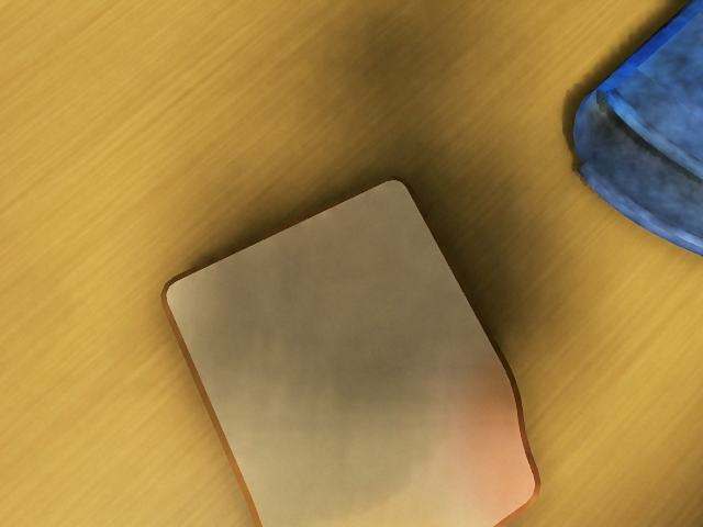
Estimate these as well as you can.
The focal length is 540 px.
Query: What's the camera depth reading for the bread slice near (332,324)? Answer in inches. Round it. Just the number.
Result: 7
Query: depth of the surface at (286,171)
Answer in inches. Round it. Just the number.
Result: 8
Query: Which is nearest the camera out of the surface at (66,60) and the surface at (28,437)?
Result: surface at (28,437)
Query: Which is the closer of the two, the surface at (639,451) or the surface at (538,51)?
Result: surface at (639,451)
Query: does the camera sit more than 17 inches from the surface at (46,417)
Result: no
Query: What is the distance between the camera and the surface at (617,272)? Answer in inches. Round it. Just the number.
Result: 8
